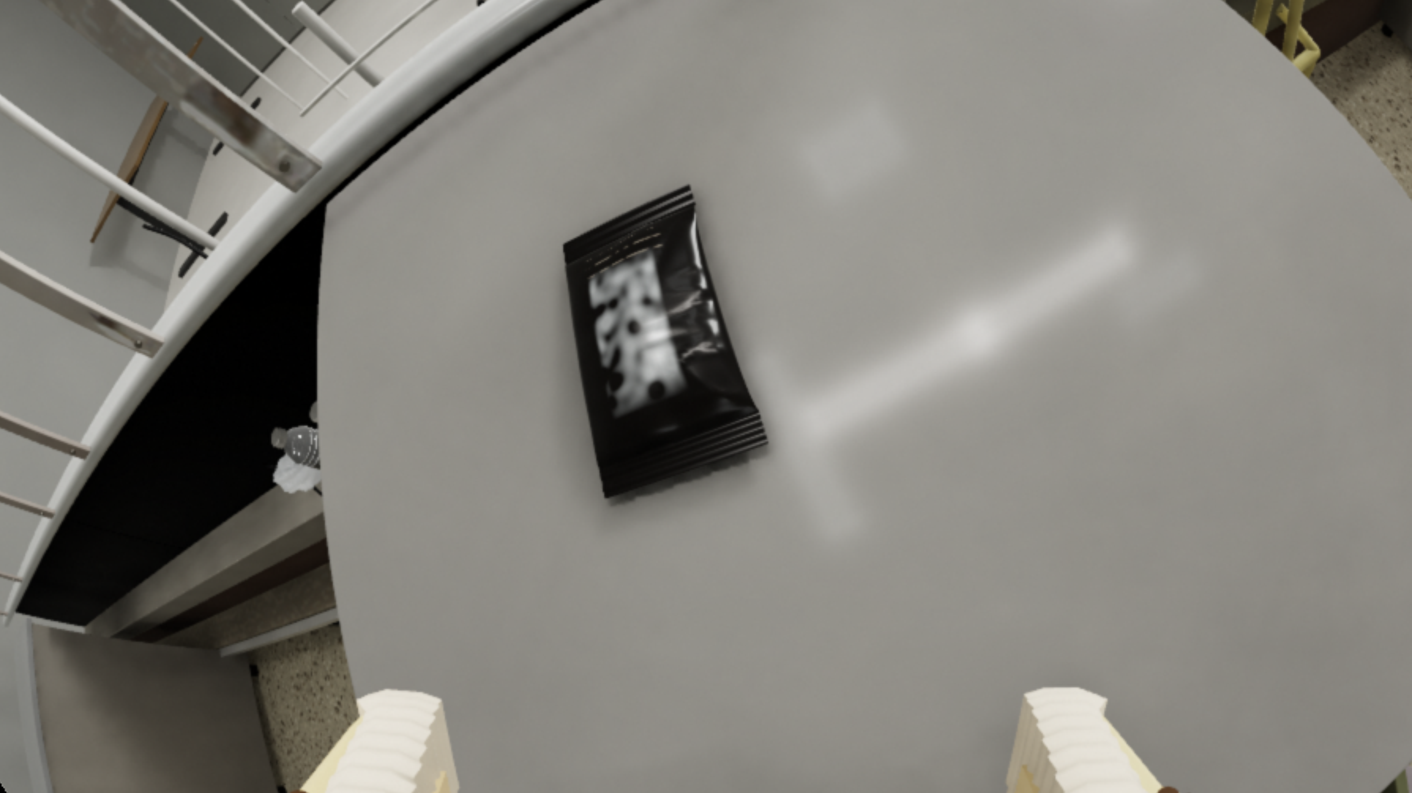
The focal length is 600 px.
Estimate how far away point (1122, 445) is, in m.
0.17
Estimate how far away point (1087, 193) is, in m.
0.20
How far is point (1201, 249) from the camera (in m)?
0.18
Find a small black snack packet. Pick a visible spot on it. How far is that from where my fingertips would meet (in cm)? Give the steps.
Where the fingertips would meet: pixel (733, 731), depth ≈ 9.5 cm
Small black snack packet: pixel (655, 412), depth ≈ 21.6 cm
Ahead = object depth − fingertip depth = 21.6 − 9.5 = 12.1 cm
Right of the fingertips ≈ -2.7 cm
Down from the fingertips ≈ -4.4 cm
Straight-line distance = √(ahead² + right² + down²) = √(12.1² + (-2.7)² + (-4.4)²) = 13.2 cm
